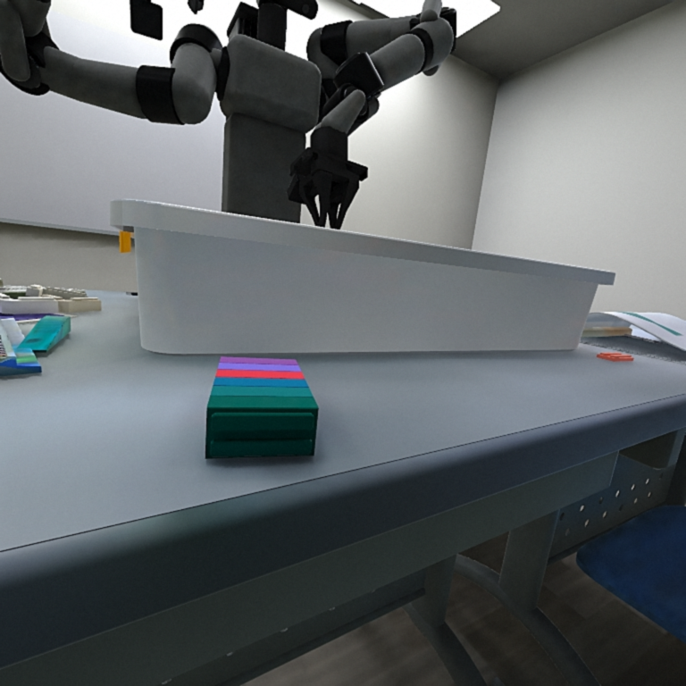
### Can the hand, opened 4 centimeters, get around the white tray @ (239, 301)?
Nope.

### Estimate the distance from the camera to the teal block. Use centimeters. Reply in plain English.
It's about 21 centimeters away.

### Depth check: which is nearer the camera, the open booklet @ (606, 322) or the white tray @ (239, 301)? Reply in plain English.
The white tray is the nearer one.

